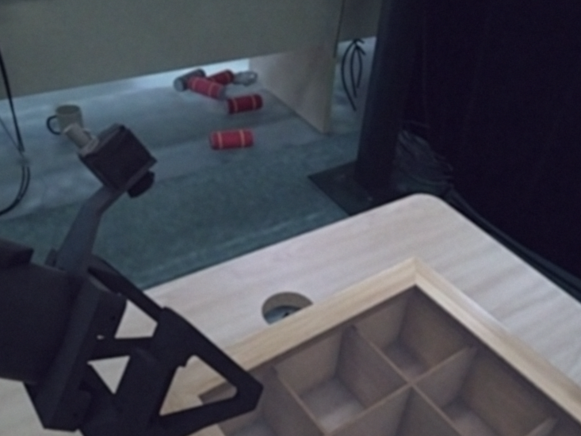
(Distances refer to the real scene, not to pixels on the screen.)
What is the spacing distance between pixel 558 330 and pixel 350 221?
0.768 feet

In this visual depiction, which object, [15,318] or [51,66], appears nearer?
[15,318]

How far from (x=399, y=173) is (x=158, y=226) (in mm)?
802

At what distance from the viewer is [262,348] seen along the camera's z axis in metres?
0.367

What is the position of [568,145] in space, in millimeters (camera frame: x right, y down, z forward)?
(681, -176, 1403)

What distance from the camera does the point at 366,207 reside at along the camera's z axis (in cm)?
172.4

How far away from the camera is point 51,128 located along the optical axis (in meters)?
1.903

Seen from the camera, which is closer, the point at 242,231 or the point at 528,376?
the point at 528,376

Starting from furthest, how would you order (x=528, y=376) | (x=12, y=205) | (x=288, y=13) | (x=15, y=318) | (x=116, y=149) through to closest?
(x=288, y=13) > (x=12, y=205) > (x=528, y=376) > (x=116, y=149) > (x=15, y=318)

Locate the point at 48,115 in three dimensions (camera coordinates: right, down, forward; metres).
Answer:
(-0.856, -0.361, 2.061)

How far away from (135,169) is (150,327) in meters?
0.241

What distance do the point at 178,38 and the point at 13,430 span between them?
140.9 centimetres

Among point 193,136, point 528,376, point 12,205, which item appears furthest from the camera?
point 193,136

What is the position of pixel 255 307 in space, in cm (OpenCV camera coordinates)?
(-3.2, 8.2, 51.6)

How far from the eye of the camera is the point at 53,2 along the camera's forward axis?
4.681 feet

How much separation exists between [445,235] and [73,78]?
49.28 inches

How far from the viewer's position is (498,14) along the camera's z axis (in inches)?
57.17

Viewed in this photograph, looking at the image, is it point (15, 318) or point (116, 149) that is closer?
point (15, 318)

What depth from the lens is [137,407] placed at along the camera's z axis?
0.238 metres

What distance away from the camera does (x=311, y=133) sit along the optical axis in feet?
6.831

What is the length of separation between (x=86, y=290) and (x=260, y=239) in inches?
52.00

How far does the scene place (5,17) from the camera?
4.553ft

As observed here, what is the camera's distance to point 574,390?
1.166 ft
